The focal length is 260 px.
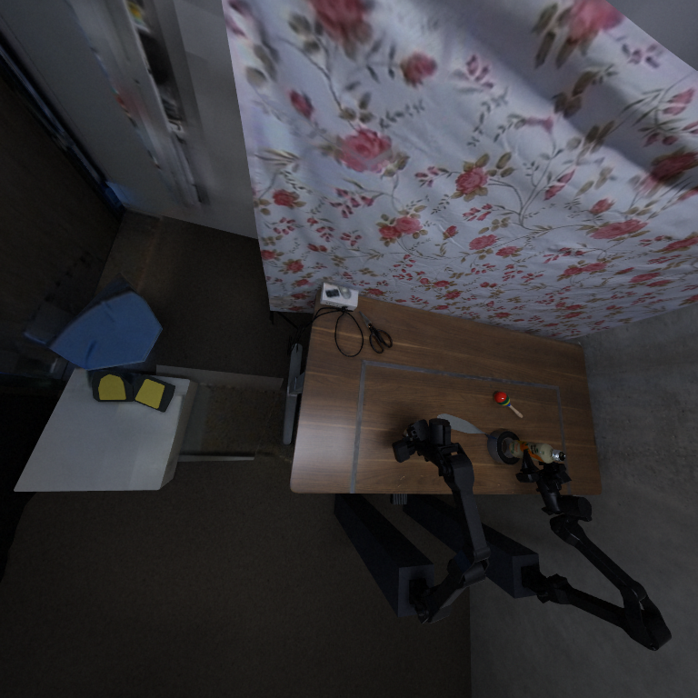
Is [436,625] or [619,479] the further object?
[436,625]

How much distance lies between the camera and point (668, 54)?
303 mm

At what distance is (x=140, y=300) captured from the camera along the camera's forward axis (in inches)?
47.36

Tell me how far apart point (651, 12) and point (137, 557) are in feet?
9.488

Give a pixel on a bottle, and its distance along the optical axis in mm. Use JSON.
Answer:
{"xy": [540, 451], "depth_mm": 906}

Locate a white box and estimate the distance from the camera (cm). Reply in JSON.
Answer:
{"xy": [350, 296], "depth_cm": 97.8}

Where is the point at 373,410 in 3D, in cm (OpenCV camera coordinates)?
(9.1, 23.1, 96.2)

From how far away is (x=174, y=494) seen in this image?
4.671 feet

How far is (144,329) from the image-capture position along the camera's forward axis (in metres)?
1.185

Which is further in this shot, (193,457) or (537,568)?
(193,457)

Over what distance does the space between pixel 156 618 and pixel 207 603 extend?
0.758 ft

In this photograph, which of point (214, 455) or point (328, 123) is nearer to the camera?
point (328, 123)

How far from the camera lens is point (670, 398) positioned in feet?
3.507

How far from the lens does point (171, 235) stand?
1698mm

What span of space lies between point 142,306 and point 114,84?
2.837 feet

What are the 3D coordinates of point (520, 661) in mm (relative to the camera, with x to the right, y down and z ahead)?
(966, 1760, 1440)

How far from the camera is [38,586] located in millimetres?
1202

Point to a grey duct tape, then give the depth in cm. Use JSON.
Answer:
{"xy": [497, 453], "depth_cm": 103.3}

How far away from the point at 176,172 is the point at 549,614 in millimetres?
3073

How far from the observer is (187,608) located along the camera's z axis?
134.4 centimetres

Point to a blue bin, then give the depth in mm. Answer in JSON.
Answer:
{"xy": [108, 323], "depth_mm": 1147}
